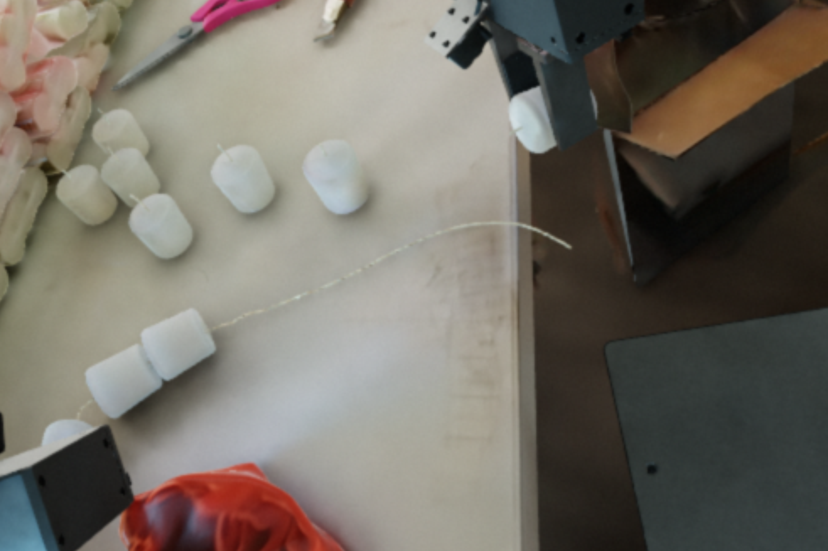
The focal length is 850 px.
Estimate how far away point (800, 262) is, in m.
1.238
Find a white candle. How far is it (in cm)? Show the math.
Position in the image: (530, 132)
Edges: (519, 93), (537, 152)
Size in the image = √((537 − 519)² + (152 − 93)²) = 62 px
Actual size ≈ 3.8 cm
Depth = focal length × actual size / size in the image = 850 × 3.8 / 62 = 52.1 cm
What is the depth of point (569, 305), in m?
1.335
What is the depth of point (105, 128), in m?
0.720
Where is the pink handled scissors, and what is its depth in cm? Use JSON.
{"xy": [221, 0], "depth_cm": 83.4}
